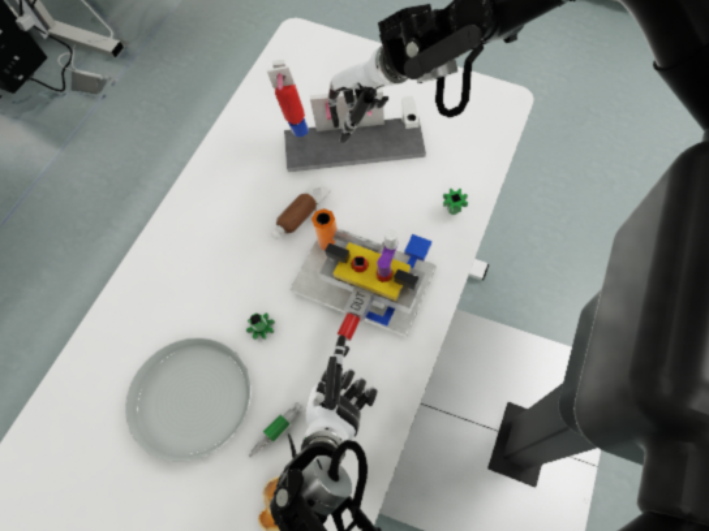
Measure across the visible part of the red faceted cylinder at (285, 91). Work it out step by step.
True size ≈ 10.3 cm
Opposite edges: (277, 67), (297, 123)
Size in the image = √((297 - 277)² + (123 - 67)²) = 59 px
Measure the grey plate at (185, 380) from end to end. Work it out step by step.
True size ≈ 18.4 cm
Opposite edges: (148, 359), (229, 440)
Size in the image = √((229 - 148)² + (440 - 359)²) = 115 px
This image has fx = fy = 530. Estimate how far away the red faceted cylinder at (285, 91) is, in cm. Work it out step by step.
Depth = focal length · true size / size in the image = 530 · 10.3 / 59 = 92.5 cm
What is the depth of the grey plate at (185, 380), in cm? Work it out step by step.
Depth = focal length · true size / size in the image = 530 · 18.4 / 115 = 84.8 cm
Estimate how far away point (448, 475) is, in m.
1.479
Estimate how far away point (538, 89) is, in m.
2.059
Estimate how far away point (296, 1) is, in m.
2.219
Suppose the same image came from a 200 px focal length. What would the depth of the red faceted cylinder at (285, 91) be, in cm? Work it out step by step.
Depth = focal length · true size / size in the image = 200 · 10.3 / 59 = 34.9 cm
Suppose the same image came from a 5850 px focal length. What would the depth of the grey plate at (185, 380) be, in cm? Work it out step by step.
Depth = focal length · true size / size in the image = 5850 · 18.4 / 115 = 936.0 cm
